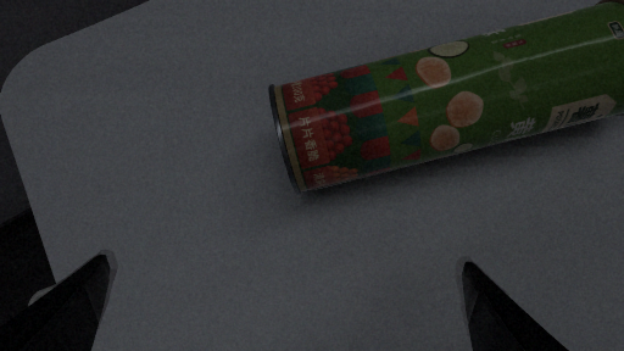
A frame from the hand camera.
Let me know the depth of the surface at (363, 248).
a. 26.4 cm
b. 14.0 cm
a
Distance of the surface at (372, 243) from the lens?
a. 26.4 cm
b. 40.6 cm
a
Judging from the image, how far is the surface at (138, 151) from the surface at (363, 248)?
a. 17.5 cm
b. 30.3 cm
a
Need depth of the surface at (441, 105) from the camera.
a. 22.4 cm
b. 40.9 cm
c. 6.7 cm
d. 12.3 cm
a
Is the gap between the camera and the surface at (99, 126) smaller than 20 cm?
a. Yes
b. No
b
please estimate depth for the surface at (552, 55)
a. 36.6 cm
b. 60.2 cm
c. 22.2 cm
c
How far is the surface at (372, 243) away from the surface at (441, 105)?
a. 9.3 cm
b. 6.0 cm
a
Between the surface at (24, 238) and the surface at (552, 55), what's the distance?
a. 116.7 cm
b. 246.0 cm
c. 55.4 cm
a
